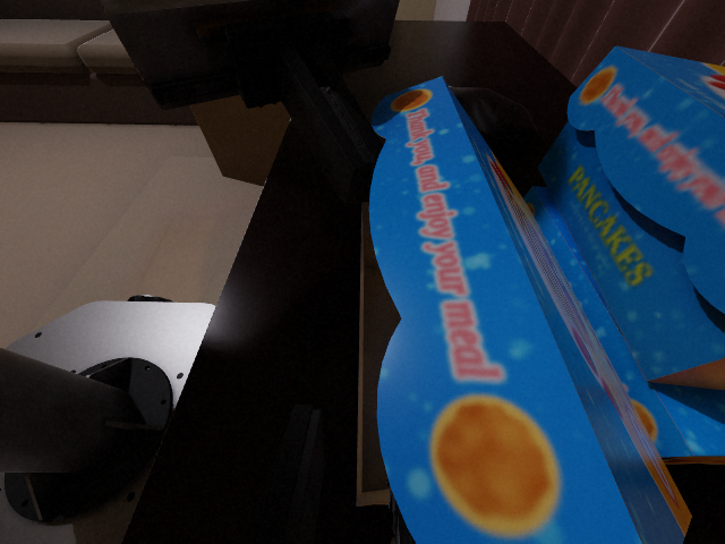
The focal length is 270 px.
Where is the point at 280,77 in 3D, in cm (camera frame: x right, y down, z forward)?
(-4.2, -9.9, 13.8)

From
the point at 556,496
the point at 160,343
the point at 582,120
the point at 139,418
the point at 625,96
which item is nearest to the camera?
the point at 556,496

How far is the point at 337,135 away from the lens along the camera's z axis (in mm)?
117

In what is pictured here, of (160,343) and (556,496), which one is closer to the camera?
(556,496)

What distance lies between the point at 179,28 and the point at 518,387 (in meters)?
0.182

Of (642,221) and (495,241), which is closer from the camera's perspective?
(495,241)

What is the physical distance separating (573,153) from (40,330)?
973 mm

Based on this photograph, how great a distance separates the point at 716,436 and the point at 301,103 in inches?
8.76

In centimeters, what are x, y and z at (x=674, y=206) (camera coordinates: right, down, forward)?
(12.3, -2.6, 10.7)

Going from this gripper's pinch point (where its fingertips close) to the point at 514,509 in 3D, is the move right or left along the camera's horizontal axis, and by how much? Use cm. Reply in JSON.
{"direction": "right", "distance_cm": 2.5}

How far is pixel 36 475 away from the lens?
0.397 m

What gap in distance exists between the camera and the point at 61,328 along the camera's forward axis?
605 mm

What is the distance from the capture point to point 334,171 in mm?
132

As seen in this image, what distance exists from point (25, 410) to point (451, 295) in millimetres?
535

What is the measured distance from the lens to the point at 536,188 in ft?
0.647

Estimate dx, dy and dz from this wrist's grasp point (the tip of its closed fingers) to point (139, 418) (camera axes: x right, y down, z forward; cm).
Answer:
(-40.0, 20.4, 39.1)

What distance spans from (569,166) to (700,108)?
0.226 feet

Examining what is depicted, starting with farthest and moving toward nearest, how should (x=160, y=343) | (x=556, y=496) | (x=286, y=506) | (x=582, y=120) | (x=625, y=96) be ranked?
(x=160, y=343)
(x=582, y=120)
(x=625, y=96)
(x=286, y=506)
(x=556, y=496)

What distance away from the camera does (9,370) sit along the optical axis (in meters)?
0.324

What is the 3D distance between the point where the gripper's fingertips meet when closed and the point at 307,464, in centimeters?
2.8

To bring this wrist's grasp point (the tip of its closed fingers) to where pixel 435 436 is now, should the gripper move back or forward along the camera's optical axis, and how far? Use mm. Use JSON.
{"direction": "back", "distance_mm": 52}

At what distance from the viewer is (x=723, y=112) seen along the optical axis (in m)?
0.103

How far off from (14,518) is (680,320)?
815mm

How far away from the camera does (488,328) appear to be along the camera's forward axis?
0.185ft

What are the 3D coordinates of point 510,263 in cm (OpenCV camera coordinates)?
(3.4, -0.2, 6.3)

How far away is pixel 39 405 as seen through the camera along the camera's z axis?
1.136 ft

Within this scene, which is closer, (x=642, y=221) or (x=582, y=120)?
(x=642, y=221)
